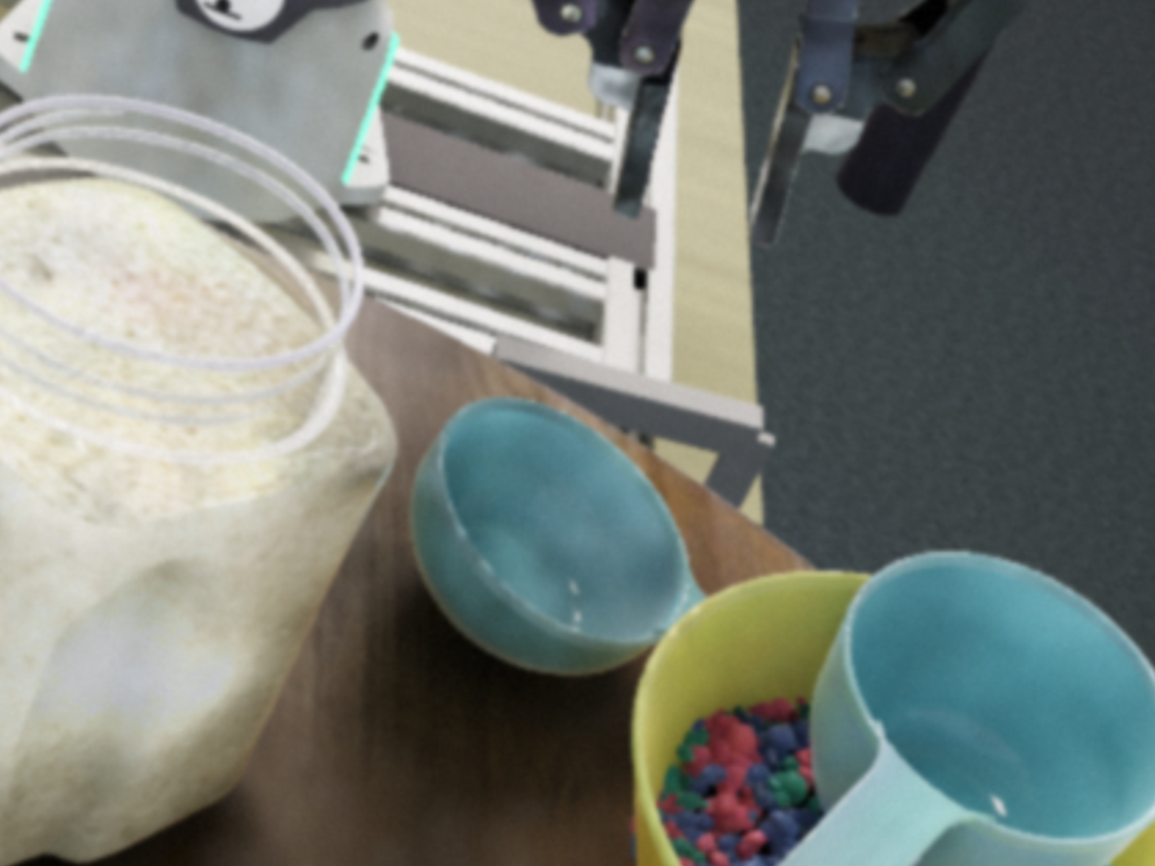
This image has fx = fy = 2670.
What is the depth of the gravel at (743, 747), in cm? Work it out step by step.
Actual span ~ 3.0 cm
Edges: (722, 708), (779, 810)
Span in pixels = sqrt((779 - 722)**2 + (810 - 708)**2) = 117 px
Distance = focal length * actual span / span in pixels = 2670 * 3.0 / 117 = 68.5 cm
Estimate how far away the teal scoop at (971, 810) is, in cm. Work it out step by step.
Actual span ~ 7.7 cm
Edges: (810, 749), (1110, 863)
Span in pixels = sqrt((1110 - 810)**2 + (863 - 749)**2) = 321 px
Distance = focal length * actual span / span in pixels = 2670 * 7.7 / 321 = 64.0 cm
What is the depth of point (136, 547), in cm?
52.7
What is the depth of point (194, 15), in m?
1.107
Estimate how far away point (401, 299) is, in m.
1.192
